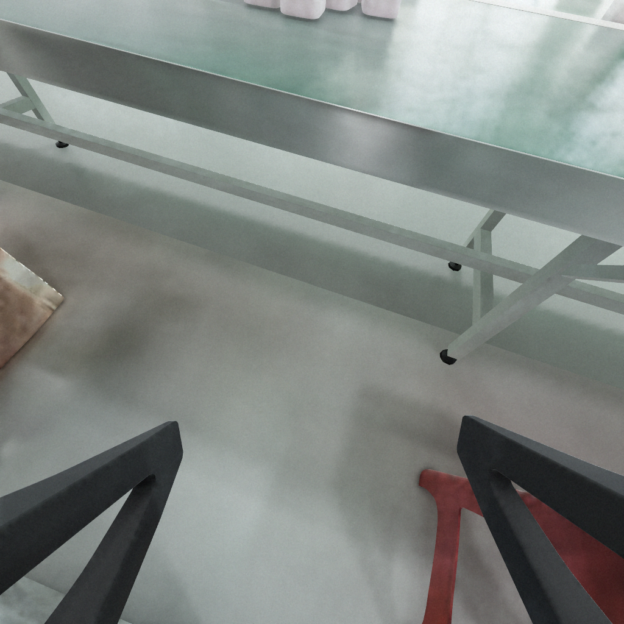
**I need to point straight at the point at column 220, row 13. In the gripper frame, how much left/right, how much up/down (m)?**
0.06 meters to the left and 0.20 meters up

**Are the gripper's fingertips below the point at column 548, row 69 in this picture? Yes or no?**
yes

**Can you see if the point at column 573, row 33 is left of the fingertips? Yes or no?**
no

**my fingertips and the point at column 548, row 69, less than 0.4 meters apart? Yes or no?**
yes

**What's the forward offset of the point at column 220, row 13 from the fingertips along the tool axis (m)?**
about 0.16 meters

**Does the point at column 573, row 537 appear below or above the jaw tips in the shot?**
below

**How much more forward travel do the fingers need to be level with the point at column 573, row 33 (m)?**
about 0.25 meters

